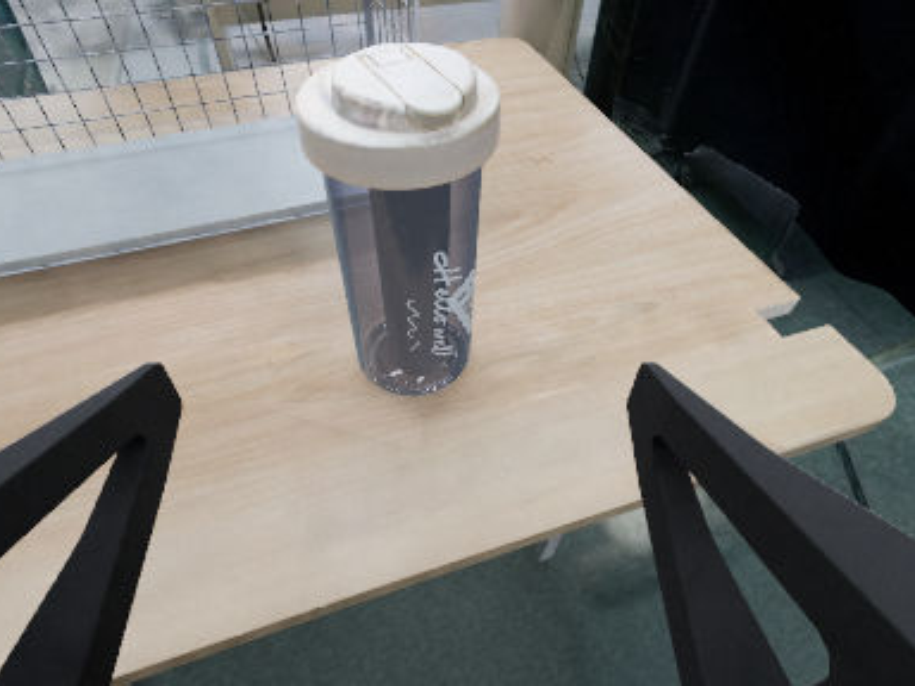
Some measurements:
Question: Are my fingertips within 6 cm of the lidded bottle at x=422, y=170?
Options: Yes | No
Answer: No

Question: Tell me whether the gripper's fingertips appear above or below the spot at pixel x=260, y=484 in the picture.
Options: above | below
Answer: above

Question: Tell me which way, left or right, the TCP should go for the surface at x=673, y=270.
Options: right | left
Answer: right

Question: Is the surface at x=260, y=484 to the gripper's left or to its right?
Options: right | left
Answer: left

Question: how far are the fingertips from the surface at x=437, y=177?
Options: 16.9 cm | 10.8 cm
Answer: 10.8 cm

